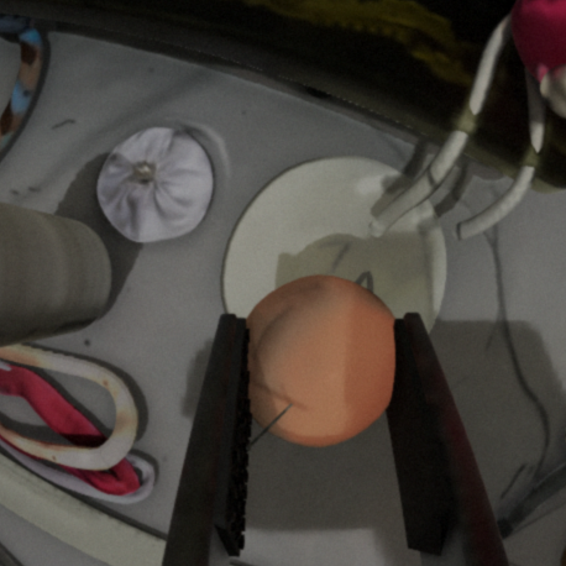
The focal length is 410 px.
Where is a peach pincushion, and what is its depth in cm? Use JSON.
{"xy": [295, 381], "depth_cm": 9.0}
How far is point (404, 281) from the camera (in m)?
0.161
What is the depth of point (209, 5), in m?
0.090
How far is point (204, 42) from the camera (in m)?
0.097
